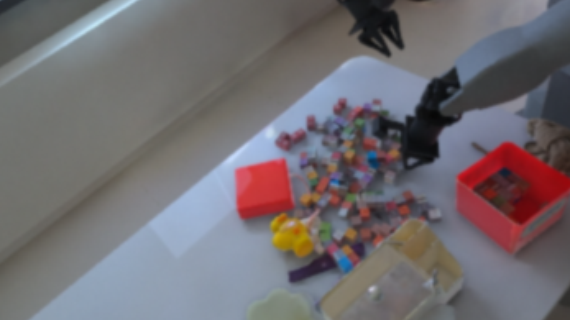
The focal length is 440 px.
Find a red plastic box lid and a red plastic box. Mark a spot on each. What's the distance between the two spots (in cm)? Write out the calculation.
Red plastic box lid: at (273, 176), depth ≈ 106.4 cm
Red plastic box: at (552, 186), depth ≈ 81.9 cm
Offset in the image plane ≈ 50.9 cm
Depth offset = 106.4 − 81.9 = 24.5 cm
Total distance = √(offset in the image plane² + depth offset²) = √(50.9² + 24.5²) = 56.5 cm
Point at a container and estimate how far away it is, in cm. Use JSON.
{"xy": [373, 307], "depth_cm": 73.6}
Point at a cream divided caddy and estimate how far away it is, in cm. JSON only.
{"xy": [429, 250], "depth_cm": 79.2}
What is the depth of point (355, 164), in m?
1.038
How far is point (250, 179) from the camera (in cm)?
107.7
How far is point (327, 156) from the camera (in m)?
1.078
